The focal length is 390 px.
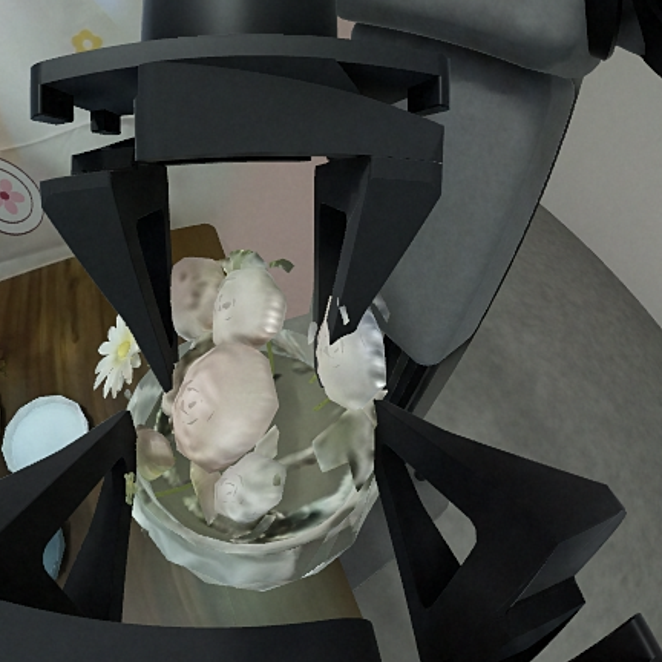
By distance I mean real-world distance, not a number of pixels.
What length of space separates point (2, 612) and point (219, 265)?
0.124 metres

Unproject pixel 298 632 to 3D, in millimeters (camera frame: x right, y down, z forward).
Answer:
(-2, 32, 32)

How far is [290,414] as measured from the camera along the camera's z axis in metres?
0.136

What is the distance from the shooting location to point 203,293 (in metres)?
0.122

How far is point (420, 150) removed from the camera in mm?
81

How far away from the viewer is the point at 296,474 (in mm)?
121

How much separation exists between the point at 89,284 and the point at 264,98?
1.833ft

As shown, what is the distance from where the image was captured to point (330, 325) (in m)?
0.116

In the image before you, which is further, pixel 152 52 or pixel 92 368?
pixel 92 368

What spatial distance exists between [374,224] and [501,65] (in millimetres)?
185

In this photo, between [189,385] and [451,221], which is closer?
[189,385]

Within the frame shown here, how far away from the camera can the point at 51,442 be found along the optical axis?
1.100 feet

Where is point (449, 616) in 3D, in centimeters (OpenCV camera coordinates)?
(2.8, 6.1, 6.7)

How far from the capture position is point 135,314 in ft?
0.309

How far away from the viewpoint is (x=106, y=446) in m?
0.080

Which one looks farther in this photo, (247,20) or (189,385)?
(189,385)

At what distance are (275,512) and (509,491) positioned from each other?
0.259 ft
